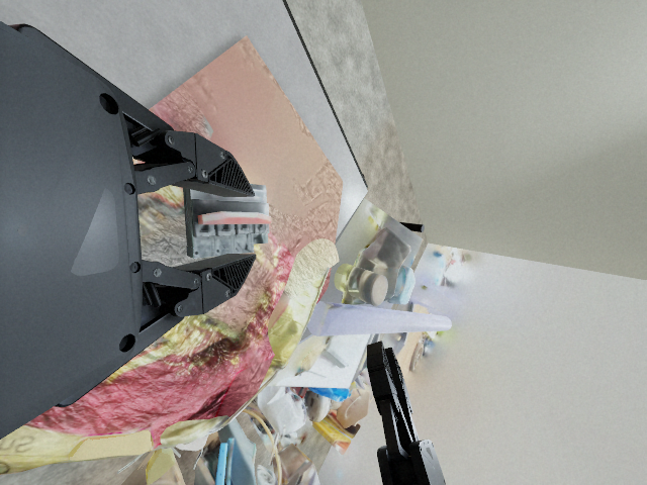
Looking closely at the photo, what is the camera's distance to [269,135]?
38.6 cm

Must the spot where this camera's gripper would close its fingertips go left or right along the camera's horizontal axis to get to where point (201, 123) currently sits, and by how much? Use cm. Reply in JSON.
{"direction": "left", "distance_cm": 10.2}

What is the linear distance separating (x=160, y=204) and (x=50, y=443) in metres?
0.291

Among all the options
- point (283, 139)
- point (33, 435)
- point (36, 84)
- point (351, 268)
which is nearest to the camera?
point (36, 84)

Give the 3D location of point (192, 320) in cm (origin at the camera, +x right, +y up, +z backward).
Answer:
(-19.1, -11.5, -32.6)

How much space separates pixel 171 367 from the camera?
31.1 centimetres

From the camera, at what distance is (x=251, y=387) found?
39.1 centimetres

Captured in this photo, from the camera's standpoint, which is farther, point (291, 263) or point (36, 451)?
point (291, 263)

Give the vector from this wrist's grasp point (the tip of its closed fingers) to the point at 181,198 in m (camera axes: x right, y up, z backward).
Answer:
(-0.126, 0.046, -0.114)

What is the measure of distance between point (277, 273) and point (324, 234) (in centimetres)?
14.1

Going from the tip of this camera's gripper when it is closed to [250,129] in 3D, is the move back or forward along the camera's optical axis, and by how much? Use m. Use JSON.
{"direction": "forward", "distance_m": 0.167}

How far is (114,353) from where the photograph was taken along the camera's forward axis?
0.208 ft

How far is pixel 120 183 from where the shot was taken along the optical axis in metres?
0.064

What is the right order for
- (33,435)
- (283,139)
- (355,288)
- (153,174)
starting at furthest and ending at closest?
(355,288)
(283,139)
(33,435)
(153,174)

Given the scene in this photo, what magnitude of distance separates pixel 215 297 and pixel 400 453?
28.1 cm

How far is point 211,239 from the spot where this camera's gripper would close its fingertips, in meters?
0.119

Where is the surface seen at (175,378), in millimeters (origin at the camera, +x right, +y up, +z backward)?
(-210, -193, -315)

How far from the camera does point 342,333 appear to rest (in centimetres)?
57.4

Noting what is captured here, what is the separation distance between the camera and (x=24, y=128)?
4.5cm

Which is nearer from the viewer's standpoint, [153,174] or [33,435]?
[153,174]

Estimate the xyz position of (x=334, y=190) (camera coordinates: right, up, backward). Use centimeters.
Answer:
(2.4, 11.7, -50.1)

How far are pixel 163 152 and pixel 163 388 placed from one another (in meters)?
0.349

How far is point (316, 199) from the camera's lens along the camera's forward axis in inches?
18.68

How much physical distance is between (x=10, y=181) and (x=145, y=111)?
6.8 centimetres

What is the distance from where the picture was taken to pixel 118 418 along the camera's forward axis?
0.281 metres

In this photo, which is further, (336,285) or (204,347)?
(336,285)

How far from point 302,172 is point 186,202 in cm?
22.2
